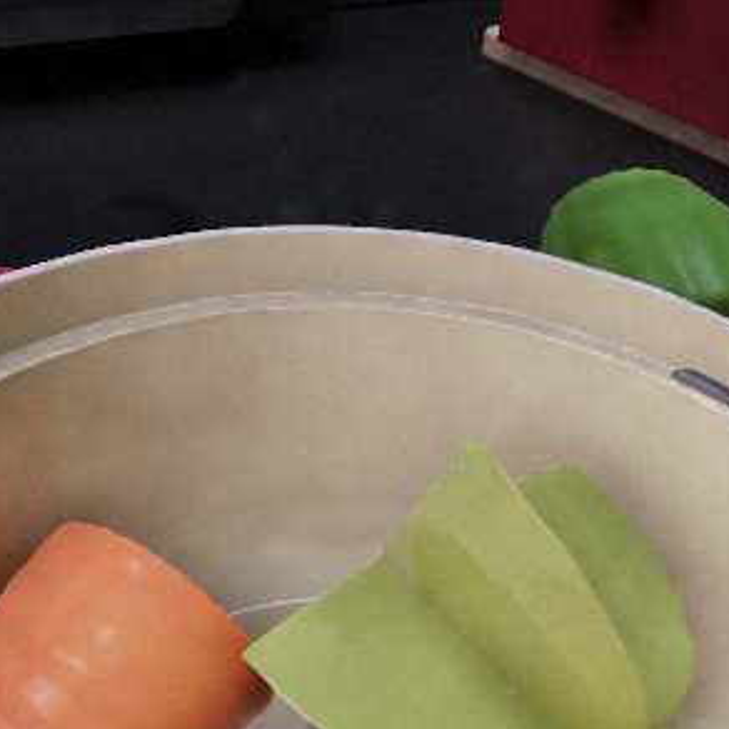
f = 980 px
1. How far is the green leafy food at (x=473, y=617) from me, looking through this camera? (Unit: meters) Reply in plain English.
Its depth is about 0.10 m.
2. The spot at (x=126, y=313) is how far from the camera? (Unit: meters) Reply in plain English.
I'd estimate 0.12 m.
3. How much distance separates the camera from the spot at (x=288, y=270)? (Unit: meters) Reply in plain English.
0.13 m, roughly.
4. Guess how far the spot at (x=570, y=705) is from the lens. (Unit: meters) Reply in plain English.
Depth: 0.10 m.
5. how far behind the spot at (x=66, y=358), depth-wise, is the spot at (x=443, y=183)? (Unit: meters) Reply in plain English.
The spot at (x=443, y=183) is 0.17 m farther back.
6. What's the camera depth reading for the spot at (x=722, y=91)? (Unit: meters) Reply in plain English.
Close to 0.30 m.
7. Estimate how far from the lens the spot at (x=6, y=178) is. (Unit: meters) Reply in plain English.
It's roughly 0.26 m from the lens.
